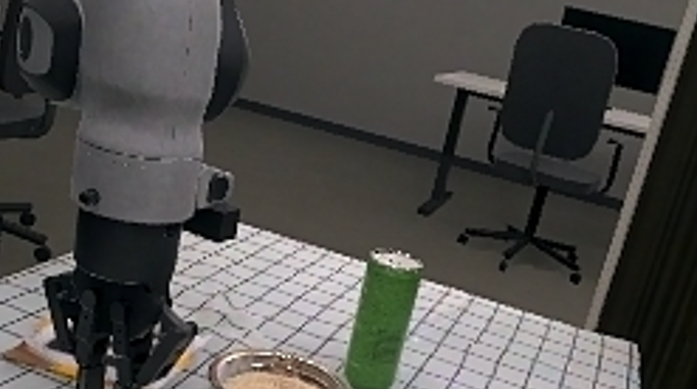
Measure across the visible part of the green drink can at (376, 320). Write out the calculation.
True span ≈ 5.4 cm
Opposite edges: (355, 315), (408, 328)
Span in pixels = sqrt((408 - 355)^2 + (328 - 315)^2) = 55 px
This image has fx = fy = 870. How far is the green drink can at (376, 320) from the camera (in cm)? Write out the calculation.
Distance from the camera = focal length * true span / span in pixels = 870 * 5.4 / 55 = 85.4 cm
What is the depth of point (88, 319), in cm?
65.3
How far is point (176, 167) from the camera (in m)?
0.595
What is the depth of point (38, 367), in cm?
78.8
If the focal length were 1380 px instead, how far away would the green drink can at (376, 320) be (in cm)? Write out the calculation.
Distance from the camera = focal length * true span / span in pixels = 1380 * 5.4 / 55 = 135.5 cm
